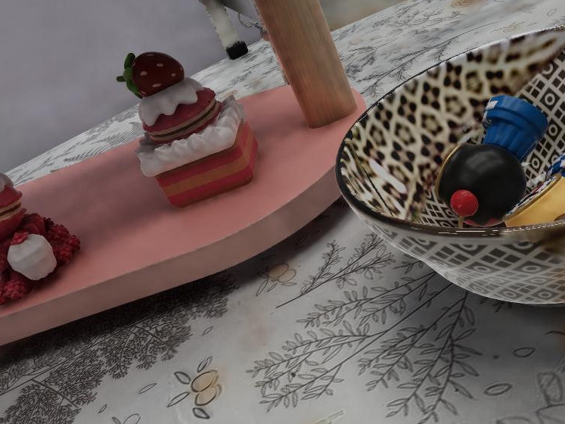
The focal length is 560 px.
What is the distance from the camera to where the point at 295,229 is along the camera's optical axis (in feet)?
0.82

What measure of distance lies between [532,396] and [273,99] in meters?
0.26

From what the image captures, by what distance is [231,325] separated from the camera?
24.1cm

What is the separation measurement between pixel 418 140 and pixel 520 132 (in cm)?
4.1

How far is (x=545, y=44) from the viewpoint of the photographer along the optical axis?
0.21 m

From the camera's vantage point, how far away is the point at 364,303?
0.713ft

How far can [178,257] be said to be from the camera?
246 millimetres

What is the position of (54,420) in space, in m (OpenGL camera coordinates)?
(-0.094, -0.086, -0.238)

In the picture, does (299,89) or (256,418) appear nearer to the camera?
(256,418)

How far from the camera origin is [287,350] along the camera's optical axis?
0.21 metres

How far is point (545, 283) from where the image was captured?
0.471 ft

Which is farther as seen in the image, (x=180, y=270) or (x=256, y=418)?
(x=180, y=270)

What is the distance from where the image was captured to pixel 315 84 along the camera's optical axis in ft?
0.93

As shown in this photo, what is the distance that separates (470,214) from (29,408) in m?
0.20

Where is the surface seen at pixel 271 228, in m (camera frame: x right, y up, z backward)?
(-0.005, -0.007, -0.245)

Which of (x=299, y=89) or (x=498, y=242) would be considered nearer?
(x=498, y=242)

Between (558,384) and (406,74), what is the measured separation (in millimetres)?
275
